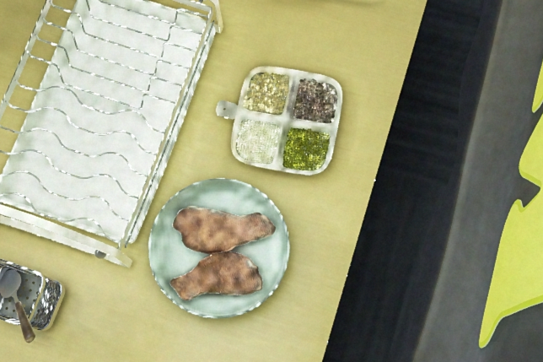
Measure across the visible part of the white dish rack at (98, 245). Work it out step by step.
Actual size ≈ 25.1 cm
Opposite edges: (10, 82), (167, 134)
Size in the image = √((167 - 10)² + (134 - 82)²) = 165 px
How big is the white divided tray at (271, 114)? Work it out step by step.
Actual size ≈ 18.7 cm
Opposite edges: (216, 107), (337, 129)
Size in the image = √((337 - 216)² + (129 - 107)²) = 123 px
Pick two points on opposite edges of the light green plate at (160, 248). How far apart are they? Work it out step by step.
Actual size ≈ 20.9 cm
Opposite edges: (148, 248), (289, 248)
Size in the image = 289 - 148 = 141 px
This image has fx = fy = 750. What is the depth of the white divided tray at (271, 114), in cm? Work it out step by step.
Distance from the camera = focal length × actual size / size in the image = 750 × 18.7 / 123 = 114.0 cm
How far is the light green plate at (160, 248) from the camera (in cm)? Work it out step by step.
Distance from the camera = focal length × actual size / size in the image = 750 × 20.9 / 141 = 111.2 cm
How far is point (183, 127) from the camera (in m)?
1.170
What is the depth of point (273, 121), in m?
1.147
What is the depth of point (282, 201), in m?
1.139
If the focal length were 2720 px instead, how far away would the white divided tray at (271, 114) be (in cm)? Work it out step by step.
Distance from the camera = focal length × actual size / size in the image = 2720 × 18.7 / 123 = 413.5 cm
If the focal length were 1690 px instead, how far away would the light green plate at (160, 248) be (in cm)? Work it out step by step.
Distance from the camera = focal length × actual size / size in the image = 1690 × 20.9 / 141 = 250.5 cm
